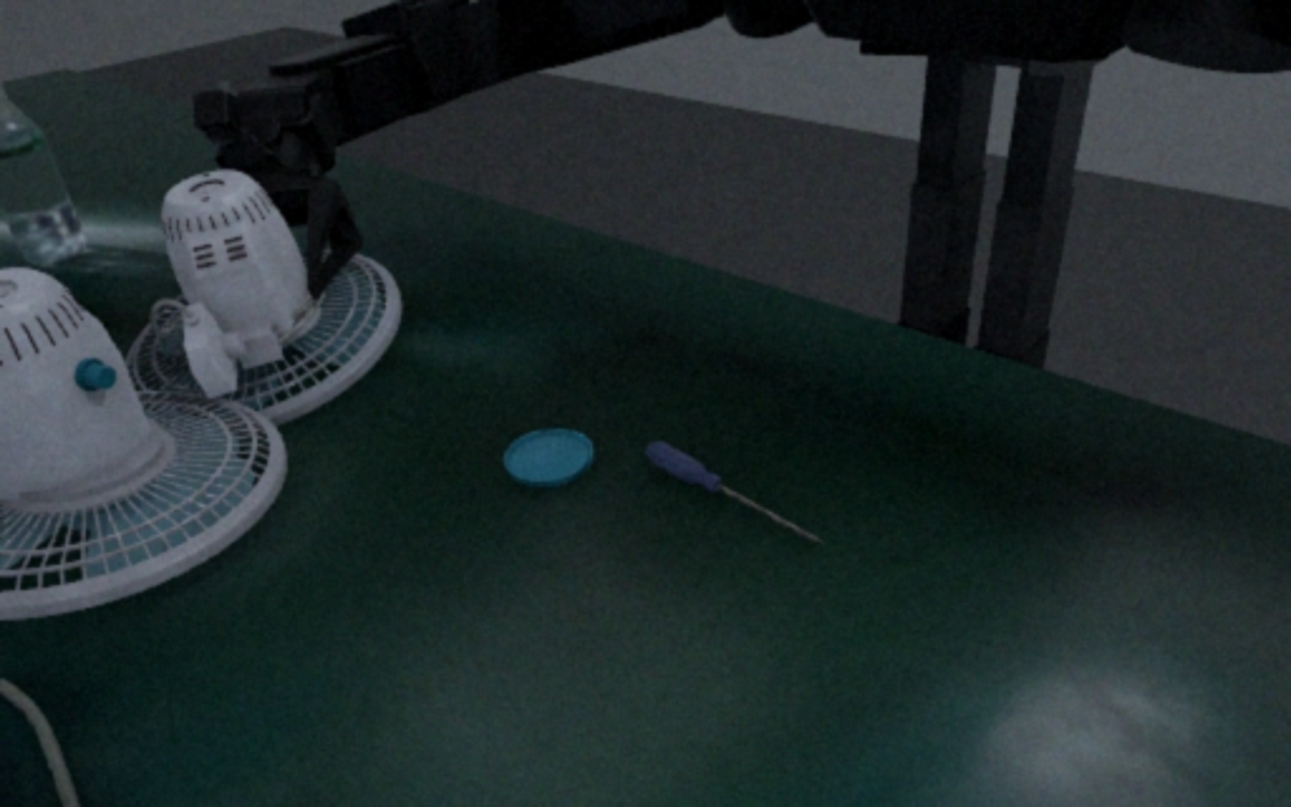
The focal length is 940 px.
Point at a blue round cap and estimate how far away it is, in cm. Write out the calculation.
Pixel: (568, 450)
Edges: (504, 457), (592, 457)
Apparent span = 592 - 504 = 88 px
Actual span ~ 5.9 cm
Depth = focal length * actual span / apparent span = 940 * 5.9 / 88 = 63.0 cm
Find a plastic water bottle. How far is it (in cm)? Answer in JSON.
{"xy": [41, 213], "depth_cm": 94.6}
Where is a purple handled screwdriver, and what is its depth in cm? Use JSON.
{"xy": [712, 482], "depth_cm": 57.9}
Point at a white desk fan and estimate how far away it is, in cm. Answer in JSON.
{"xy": [210, 261], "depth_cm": 63.8}
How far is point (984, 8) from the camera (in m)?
0.737
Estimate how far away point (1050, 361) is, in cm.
210.3
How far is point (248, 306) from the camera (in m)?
0.659
